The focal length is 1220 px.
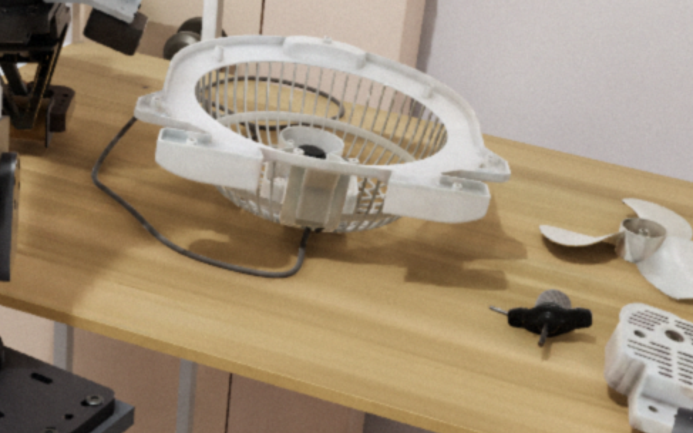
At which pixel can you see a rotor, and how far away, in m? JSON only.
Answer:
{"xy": [545, 319], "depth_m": 0.816}

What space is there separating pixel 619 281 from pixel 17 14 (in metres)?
0.490

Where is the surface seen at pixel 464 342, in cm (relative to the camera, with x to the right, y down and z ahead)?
(7.8, 8.4, 81.1)

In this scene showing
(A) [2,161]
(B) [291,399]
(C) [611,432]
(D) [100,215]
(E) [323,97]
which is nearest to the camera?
(A) [2,161]

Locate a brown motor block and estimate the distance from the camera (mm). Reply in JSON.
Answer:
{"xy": [59, 107], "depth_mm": 998}

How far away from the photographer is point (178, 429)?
1.438 metres

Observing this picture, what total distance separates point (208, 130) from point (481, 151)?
8.02 inches

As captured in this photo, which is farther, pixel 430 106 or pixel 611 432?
pixel 430 106

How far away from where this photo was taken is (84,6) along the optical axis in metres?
1.347

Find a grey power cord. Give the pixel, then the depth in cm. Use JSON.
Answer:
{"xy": [192, 255], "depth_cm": 86.8}

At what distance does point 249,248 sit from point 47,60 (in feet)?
0.724

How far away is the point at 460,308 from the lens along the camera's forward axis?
85.2 centimetres

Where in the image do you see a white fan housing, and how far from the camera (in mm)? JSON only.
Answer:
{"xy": [438, 194], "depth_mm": 823}

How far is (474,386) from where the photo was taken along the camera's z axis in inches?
30.06

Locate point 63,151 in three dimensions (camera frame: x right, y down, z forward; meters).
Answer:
(-0.233, -0.053, 1.015)

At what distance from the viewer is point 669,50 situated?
4.080ft

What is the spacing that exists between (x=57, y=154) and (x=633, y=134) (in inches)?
24.00

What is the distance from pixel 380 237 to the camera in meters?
0.939

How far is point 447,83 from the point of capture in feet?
4.372

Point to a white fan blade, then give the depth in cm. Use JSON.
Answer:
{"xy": [662, 244], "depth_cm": 94.2}

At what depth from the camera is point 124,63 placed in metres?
1.225

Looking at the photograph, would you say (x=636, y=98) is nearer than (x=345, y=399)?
No
